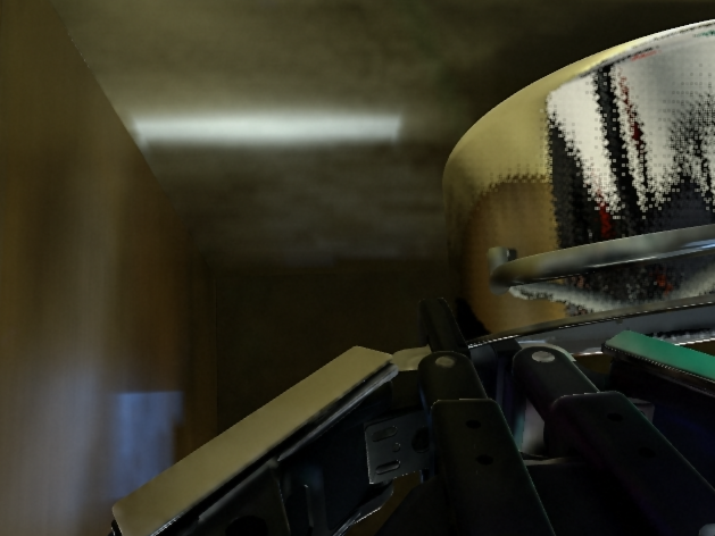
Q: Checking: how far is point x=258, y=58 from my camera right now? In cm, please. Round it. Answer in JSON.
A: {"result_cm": 16}
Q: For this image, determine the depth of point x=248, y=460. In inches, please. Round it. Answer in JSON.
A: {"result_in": 4}
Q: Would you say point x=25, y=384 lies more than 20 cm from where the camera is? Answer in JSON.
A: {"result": false}
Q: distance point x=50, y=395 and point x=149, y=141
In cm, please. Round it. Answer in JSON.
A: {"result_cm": 11}
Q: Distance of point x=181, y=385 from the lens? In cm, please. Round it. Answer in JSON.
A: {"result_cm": 30}
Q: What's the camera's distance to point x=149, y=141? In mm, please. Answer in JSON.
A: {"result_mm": 212}
